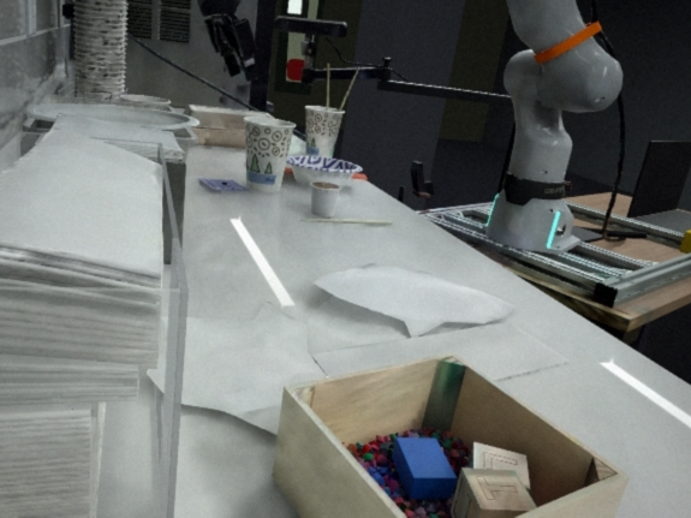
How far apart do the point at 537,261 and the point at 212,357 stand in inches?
33.81

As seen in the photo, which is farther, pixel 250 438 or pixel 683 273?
pixel 683 273

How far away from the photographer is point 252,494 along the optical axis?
1.112 feet

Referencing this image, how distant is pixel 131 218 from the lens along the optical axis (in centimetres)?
28.1

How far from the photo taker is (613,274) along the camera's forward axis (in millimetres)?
1146

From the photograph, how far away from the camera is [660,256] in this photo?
57.30 inches

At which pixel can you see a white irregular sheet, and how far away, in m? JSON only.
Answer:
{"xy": [452, 303], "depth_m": 0.615}

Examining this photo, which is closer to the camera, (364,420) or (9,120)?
(364,420)

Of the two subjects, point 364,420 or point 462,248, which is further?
point 462,248

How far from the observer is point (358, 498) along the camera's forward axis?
277 mm

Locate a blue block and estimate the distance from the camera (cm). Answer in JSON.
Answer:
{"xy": [422, 466], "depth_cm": 34.3}

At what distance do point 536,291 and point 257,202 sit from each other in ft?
1.450

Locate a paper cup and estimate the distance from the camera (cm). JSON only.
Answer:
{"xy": [261, 160], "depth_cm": 97.9}

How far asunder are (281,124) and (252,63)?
0.117m

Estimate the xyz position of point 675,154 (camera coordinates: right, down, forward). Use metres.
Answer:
(0.964, -0.305, 1.784)

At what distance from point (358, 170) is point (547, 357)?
2.032 ft

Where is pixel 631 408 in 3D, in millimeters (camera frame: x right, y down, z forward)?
(236, 123, 502)

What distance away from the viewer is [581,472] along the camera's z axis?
325 mm

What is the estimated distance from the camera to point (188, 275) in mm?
621

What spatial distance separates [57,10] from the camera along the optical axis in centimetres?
125.5
